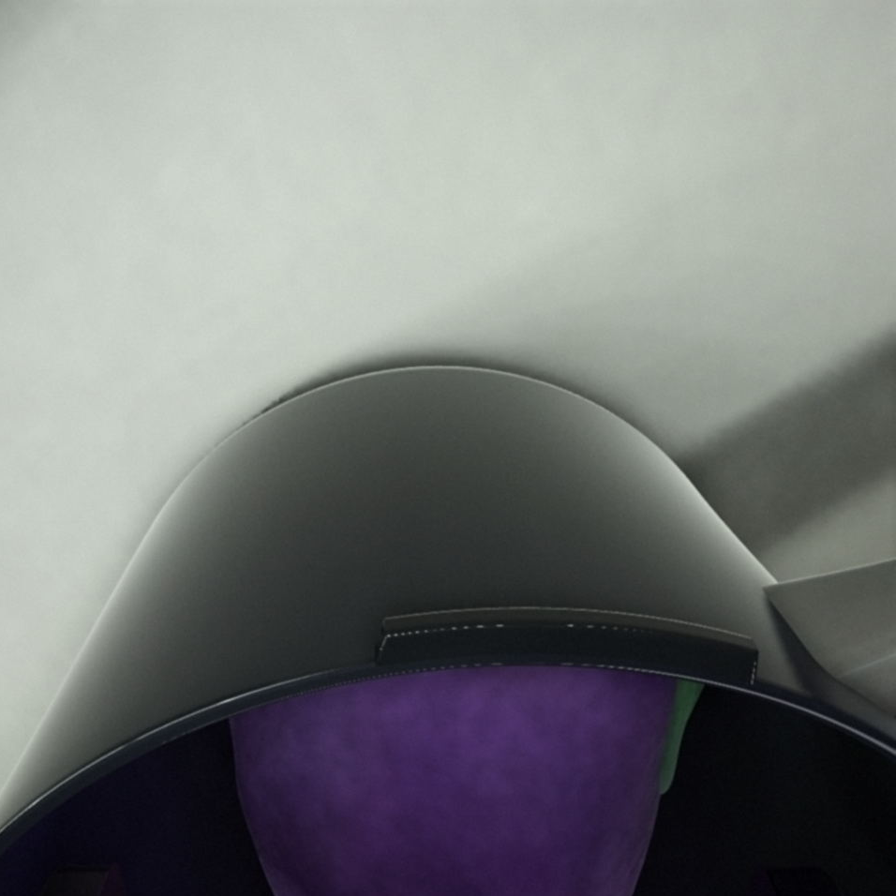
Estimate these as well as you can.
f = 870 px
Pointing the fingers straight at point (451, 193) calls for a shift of 0.003m right and 0.068m up.
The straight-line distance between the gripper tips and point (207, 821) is 0.072m.
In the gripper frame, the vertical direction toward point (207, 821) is down.
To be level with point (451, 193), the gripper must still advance 0.062m.
